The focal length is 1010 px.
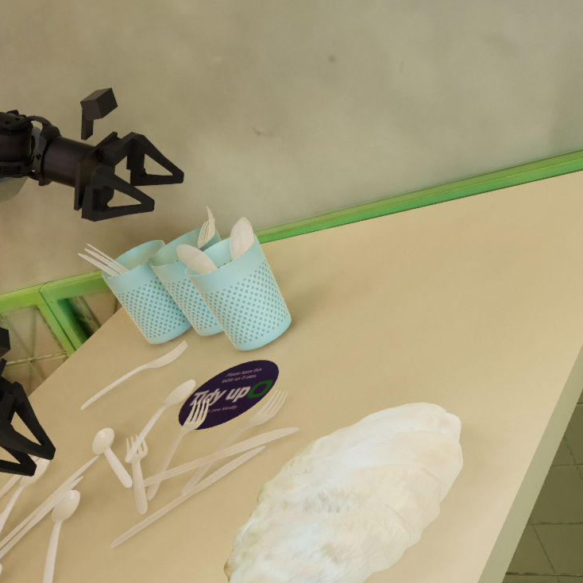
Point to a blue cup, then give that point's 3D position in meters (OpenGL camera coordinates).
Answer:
(225, 294), at (-0.073, -0.003, -1.126)

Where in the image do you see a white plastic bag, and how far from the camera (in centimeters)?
[370,463], 75.2 centimeters

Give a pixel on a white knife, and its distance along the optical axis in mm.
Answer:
(229,450), 959 mm

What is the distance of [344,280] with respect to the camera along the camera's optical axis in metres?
1.220

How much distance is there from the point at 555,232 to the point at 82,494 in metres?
0.565

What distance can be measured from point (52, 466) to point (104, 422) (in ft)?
0.257

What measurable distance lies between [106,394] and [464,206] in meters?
0.498

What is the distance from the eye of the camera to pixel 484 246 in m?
1.122

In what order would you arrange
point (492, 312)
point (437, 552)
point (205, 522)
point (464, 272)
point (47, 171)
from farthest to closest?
point (47, 171), point (464, 272), point (492, 312), point (205, 522), point (437, 552)

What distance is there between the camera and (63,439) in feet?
3.902

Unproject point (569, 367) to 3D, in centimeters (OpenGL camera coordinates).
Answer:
(23.0, -6.3, -83.9)

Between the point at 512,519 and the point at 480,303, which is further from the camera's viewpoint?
the point at 480,303

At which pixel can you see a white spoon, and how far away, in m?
[199,261], 1.179 m

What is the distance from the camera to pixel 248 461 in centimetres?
94.5

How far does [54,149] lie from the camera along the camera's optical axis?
1.242 m

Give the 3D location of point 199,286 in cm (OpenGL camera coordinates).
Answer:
(-10.3, 0.6, -113.4)

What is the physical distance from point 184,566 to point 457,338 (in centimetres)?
33.3

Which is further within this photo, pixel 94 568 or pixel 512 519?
pixel 94 568

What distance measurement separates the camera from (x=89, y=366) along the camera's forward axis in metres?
1.365

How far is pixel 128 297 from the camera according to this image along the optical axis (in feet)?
4.206

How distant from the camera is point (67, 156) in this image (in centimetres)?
123.8
